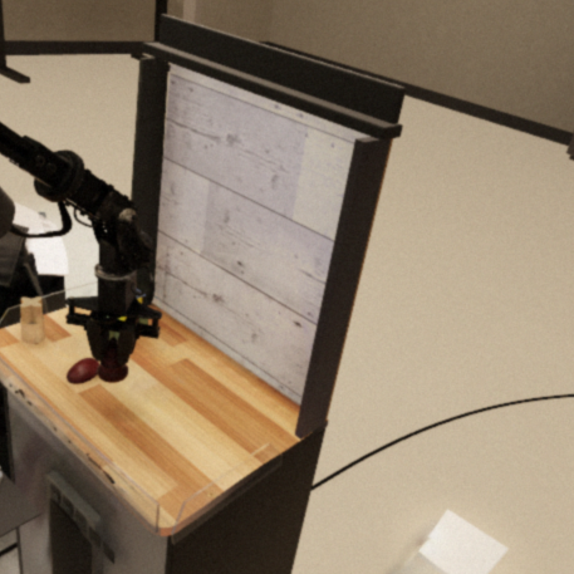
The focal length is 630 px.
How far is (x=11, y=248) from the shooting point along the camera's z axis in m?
1.04

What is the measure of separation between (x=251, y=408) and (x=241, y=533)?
14.3 centimetres

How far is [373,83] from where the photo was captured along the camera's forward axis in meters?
0.59

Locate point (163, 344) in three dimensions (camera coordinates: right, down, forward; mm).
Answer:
(-168, 79, 852)

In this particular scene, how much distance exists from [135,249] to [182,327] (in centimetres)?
28.9

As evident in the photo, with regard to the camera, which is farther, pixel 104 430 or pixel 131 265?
pixel 104 430

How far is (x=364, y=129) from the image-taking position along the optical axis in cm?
58.4

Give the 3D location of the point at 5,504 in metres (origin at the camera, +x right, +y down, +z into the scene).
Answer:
(-0.254, 0.196, 0.560)

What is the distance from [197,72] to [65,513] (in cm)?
53.8

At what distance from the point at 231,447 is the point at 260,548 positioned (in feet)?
0.55

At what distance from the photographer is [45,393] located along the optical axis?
73.2cm

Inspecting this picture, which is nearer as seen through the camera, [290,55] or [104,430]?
[290,55]

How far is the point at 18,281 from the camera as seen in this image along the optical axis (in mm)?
984

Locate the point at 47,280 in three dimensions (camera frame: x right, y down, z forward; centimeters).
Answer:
(-40.1, -1.0, 105.0)

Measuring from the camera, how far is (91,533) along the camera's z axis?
71.1 cm

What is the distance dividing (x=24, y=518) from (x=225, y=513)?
8.09 inches

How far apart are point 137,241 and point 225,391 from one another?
9.83 inches

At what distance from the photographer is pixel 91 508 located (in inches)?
28.22

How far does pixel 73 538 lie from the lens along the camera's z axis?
75.2cm

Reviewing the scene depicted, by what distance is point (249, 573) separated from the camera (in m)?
0.78

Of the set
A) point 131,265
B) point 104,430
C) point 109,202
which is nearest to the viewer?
point 109,202

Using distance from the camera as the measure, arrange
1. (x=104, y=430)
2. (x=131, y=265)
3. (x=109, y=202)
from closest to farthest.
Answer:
1. (x=109, y=202)
2. (x=131, y=265)
3. (x=104, y=430)
